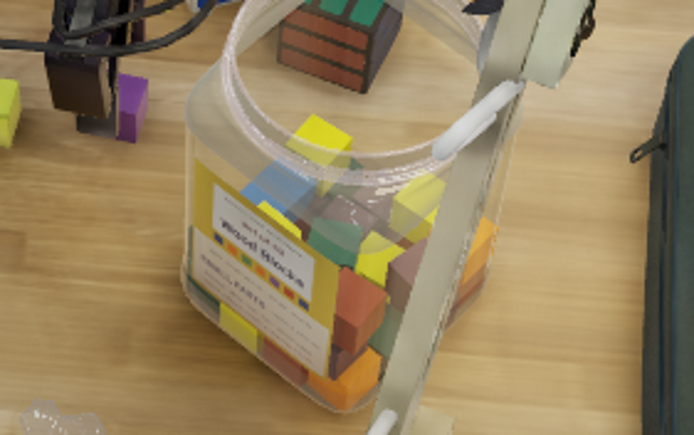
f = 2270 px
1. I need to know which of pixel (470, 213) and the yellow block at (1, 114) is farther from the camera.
That would be the yellow block at (1, 114).
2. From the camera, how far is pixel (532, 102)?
I'd estimate 1.25 meters.
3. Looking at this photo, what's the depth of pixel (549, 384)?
Its depth is about 1.15 meters.
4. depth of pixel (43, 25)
1.26 meters or so.
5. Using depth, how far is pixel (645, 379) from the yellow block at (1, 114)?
Close to 0.36 meters.
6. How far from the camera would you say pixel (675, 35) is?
Somewhere near 1.29 meters.
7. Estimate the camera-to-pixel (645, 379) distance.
Close to 1.13 meters.
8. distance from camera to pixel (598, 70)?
Its depth is about 1.27 meters.
